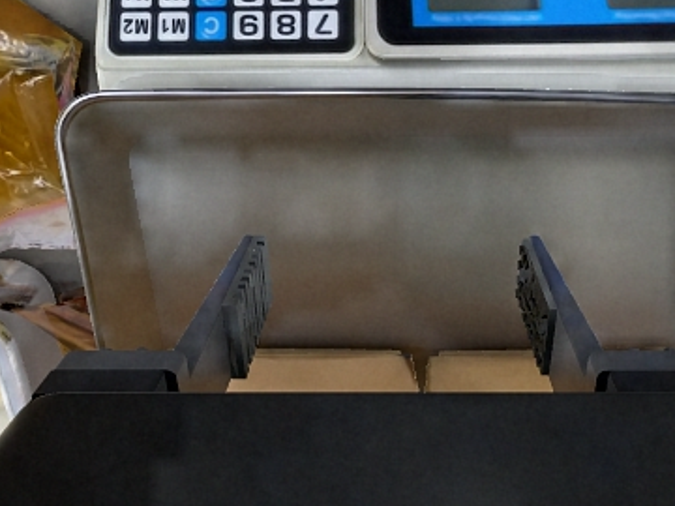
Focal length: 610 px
Question: Guess how far the surface at (x=567, y=360) is from the lens. Answer in a sentence.
Answer: It's 14.6 cm away.

Question: Which has the larger depth value, the surface at (x=66, y=452) or the surface at (x=644, y=34)? Answer in a sentence.
Answer: The surface at (x=644, y=34) is further.

Question: Based on this photo, what's the distance between the surface at (x=567, y=360) and the surface at (x=644, y=34)? Answer in a sentence.
Answer: I get 19.9 cm.

Question: Let me know whether the surface at (x=383, y=222) is farther from the camera than 15 cm. Write 1 for yes and 0 for no.
Answer: 1

Question: When you look at this photo, can you tell me which of the two, the surface at (x=222, y=476) or the surface at (x=458, y=158), is positioned farther away from the camera that took it? Answer in a sentence.
Answer: I think the surface at (x=458, y=158).

Question: In this picture, how far from the camera is the surface at (x=467, y=280)? Answer in a sentence.
Answer: Its depth is about 31.3 cm.

